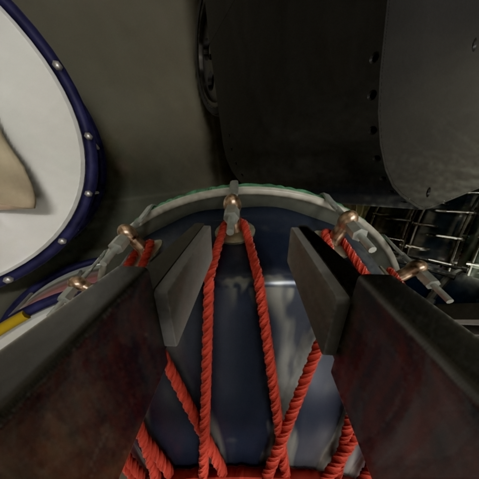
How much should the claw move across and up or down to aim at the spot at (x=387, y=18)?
right 9.4 cm, up 13.0 cm

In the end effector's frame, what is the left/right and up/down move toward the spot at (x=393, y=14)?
right 10.0 cm, up 13.5 cm

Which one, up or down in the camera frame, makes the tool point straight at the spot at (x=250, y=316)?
down

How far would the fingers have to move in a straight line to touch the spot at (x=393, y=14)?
20.1 cm

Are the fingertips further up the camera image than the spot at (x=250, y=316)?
yes

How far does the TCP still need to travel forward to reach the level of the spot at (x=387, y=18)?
10.7 cm

